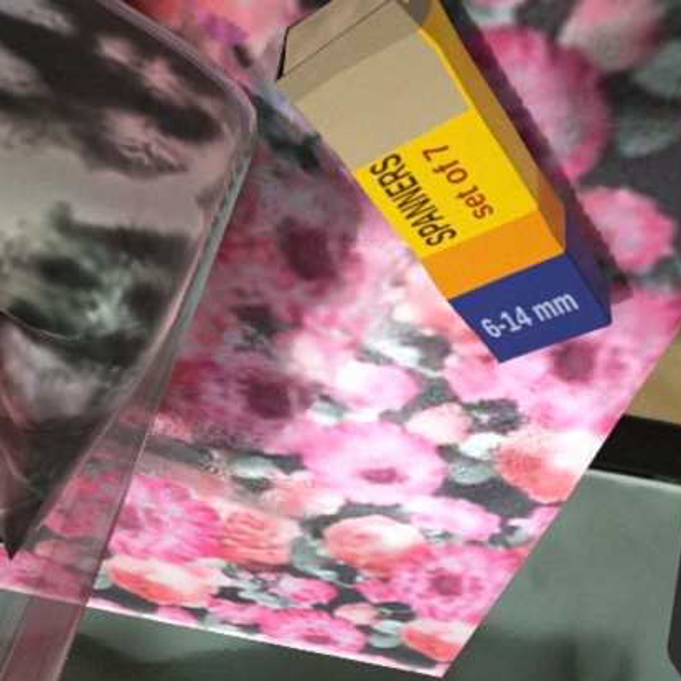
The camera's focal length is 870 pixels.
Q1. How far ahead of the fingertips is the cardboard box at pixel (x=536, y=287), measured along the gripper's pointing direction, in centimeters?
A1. The cardboard box at pixel (x=536, y=287) is 16.0 centimeters ahead.

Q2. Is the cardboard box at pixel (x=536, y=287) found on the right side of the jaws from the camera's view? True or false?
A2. true

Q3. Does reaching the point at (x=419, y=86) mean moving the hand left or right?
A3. Right!

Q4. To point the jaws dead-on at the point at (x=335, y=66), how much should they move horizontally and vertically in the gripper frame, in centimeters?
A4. To line the gripper up with the point at (x=335, y=66) in its own frame, it should move 0.2 centimeters to the right and 5.0 centimeters up.

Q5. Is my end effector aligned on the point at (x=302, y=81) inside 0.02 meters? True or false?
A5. false

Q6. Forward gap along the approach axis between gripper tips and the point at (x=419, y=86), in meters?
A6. The point at (x=419, y=86): 0.136 meters.

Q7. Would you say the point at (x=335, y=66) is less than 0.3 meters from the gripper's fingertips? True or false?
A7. true

